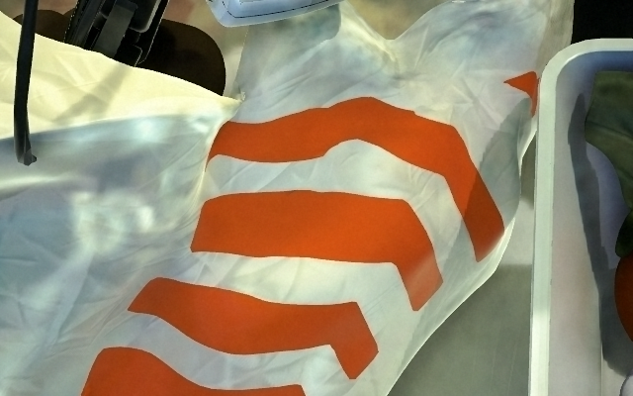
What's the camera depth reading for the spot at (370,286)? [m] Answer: 0.763 m or so.
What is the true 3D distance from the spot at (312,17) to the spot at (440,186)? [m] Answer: Looks like 0.120 m.
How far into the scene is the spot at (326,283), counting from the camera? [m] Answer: That's 0.748 m.
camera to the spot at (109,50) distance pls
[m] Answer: Its depth is about 0.734 m.
